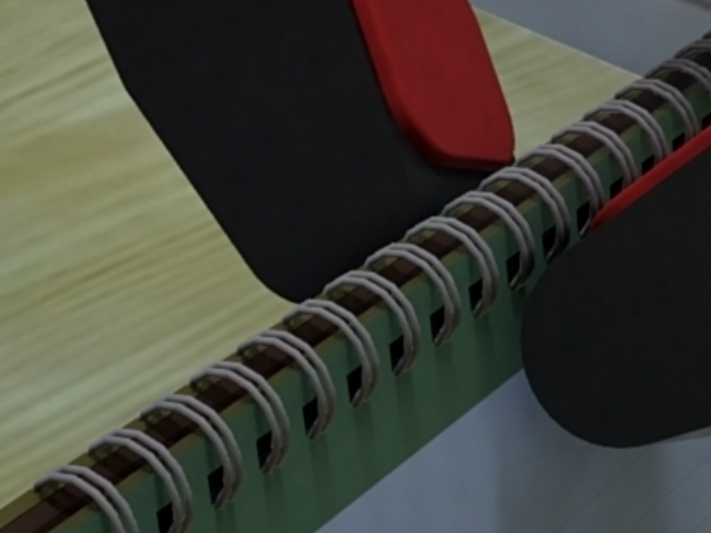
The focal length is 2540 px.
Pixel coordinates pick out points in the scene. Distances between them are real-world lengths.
Measured point to point, the spot at (571, 450) and the spot at (54, 97) are 45.4cm apart.
From the lens, the spot at (323, 423) is about 28.1cm away.
Between the spot at (571, 450) and the spot at (54, 97), the one more in the foreground is the spot at (571, 450).
The photo places the spot at (146, 292) at a depth of 66.8cm.
Of the spot at (421, 178) and the spot at (21, 62), the one with the larger depth is the spot at (21, 62).
The range from the camera to the spot at (532, 226) is 31.5cm.
The direct distance between the spot at (323, 423) and the spot at (532, 226) works out to 4.8cm.
